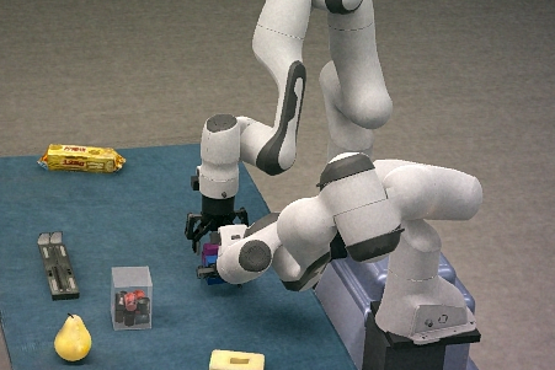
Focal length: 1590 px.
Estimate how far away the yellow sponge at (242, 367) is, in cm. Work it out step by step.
True size ≈ 11.4 cm
Edge pixels: (209, 364), (263, 369)
Size in pixels = √((263 − 209)² + (369 − 364)²) = 54 px
Depth = focal length × true size / size in pixels = 1590 × 11.4 / 54 = 335.7 cm
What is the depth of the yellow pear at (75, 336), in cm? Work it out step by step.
True size ≈ 8.3 cm
Edge pixels: (64, 358), (82, 323)
Size in pixels = √((82 − 64)² + (358 − 323)²) = 39 px
Depth = focal length × true size / size in pixels = 1590 × 8.3 / 39 = 338.4 cm
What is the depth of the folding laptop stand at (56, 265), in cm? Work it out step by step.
True size ≈ 6.3 cm
Edge pixels: (44, 269), (69, 262)
Size in pixels = √((69 − 44)² + (269 − 262)²) = 26 px
Depth = focal length × true size / size in pixels = 1590 × 6.3 / 26 = 385.3 cm
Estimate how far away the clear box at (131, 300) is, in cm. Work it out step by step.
True size ≈ 13.6 cm
Edge pixels: (131, 267), (131, 329)
Size in pixels = 329 − 267 = 62 px
Depth = focal length × true size / size in pixels = 1590 × 13.6 / 62 = 348.8 cm
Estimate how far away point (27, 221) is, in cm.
390.0
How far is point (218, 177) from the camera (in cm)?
356.2
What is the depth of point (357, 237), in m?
3.073
